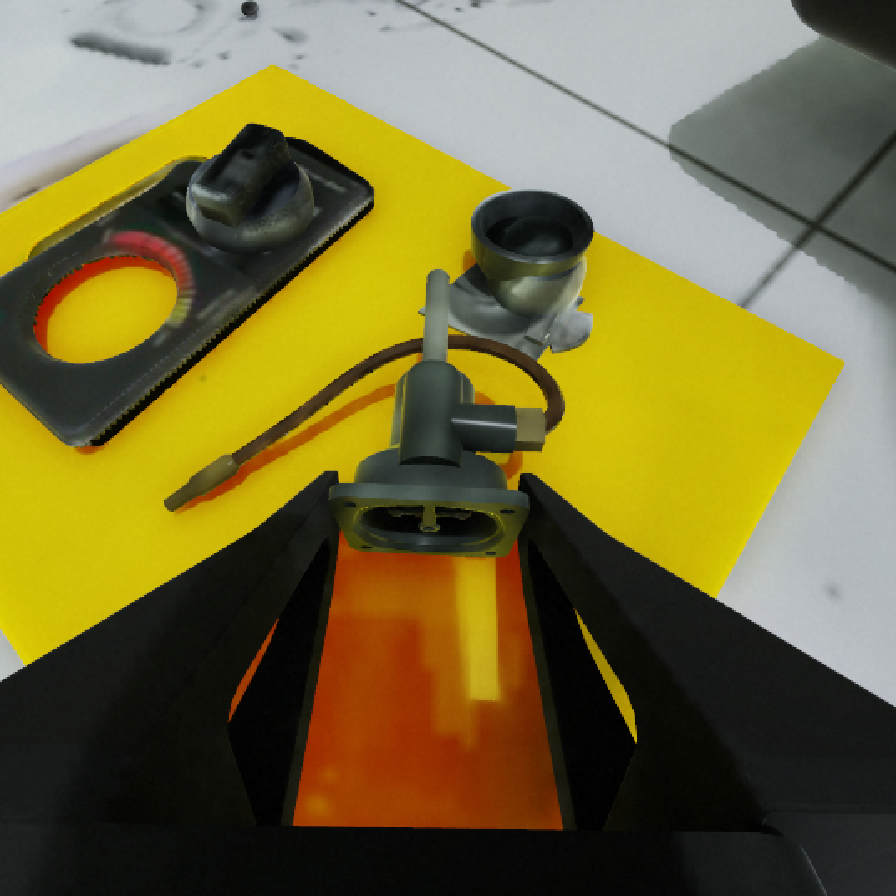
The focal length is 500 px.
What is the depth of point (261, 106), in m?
0.220
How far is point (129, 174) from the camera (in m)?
0.198
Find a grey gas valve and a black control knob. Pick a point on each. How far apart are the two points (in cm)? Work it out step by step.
Grey gas valve: pixel (472, 493), depth ≈ 9.3 cm
Black control knob: pixel (253, 219), depth ≈ 15.6 cm
Gap across the image ≈ 9.4 cm
Depth gap = 15.6 - 9.3 = 6.3 cm
Distance = √(gap across the image² + depth gap²) = √(9.4² + 6.3²) = 11.3 cm
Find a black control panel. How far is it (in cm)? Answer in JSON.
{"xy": [79, 410], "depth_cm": 13.7}
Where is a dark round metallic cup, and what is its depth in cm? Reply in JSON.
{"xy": [529, 263], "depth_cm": 14.9}
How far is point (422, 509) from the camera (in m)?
0.113
